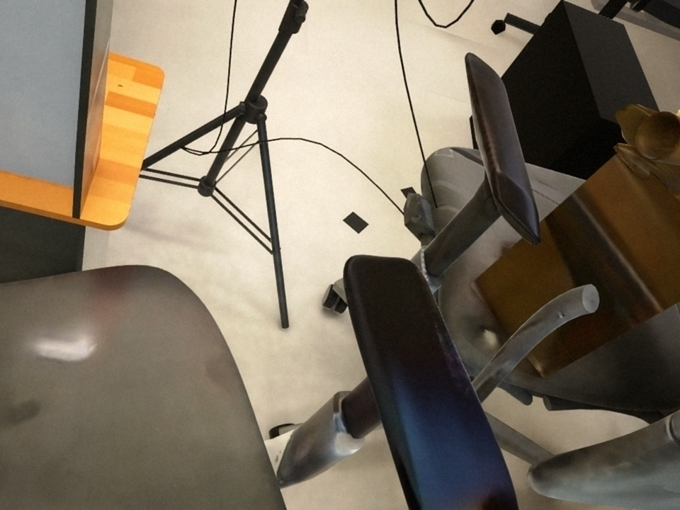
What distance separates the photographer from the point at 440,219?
1.031 m

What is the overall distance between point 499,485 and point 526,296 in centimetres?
41.2

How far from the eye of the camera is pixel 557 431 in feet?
4.992

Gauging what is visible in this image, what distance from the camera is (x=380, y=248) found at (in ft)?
5.328

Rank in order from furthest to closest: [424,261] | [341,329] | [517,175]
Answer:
[341,329] → [424,261] → [517,175]

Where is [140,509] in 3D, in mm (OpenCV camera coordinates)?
(-213, 272, 629)

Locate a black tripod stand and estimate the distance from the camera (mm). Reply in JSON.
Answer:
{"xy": [295, 17], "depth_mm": 978}

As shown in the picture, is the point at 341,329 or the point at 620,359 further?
the point at 341,329

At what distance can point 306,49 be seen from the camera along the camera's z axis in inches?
77.79

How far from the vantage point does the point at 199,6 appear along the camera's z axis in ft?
6.202

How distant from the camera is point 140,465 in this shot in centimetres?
65.4

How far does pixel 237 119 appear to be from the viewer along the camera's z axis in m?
1.167

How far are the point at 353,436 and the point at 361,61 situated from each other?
1.653m

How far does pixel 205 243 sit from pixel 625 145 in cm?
97.1

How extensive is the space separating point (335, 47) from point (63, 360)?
1.627m

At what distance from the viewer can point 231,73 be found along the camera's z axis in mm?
1777

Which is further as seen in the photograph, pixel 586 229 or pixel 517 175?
pixel 586 229

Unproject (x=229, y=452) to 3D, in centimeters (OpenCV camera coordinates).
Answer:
(-13.0, 23.4, 70.1)
